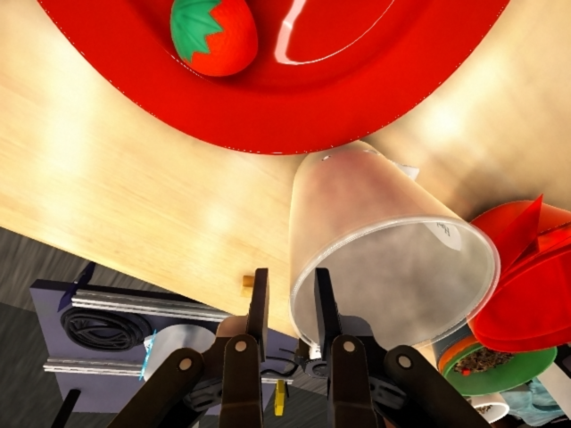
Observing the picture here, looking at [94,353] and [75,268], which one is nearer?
[94,353]

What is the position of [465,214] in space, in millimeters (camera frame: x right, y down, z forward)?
(169, 0, 263)

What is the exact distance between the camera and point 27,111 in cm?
18.4

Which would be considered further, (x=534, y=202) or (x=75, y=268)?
(x=75, y=268)

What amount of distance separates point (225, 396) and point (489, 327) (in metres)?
0.290

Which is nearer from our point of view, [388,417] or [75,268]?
[388,417]

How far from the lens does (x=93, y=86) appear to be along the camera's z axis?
17.9 centimetres

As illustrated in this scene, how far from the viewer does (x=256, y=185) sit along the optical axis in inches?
9.00

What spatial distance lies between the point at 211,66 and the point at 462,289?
179 millimetres

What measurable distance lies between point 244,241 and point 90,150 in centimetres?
13.8

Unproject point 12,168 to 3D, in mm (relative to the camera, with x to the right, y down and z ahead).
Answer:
(-199, -33, 204)

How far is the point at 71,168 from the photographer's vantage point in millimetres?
208

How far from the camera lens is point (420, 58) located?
0.552 feet

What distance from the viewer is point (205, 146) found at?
20.7cm

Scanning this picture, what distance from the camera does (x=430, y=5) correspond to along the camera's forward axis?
0.158 m

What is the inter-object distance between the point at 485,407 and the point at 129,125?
571mm

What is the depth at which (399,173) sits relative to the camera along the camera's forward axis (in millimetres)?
156
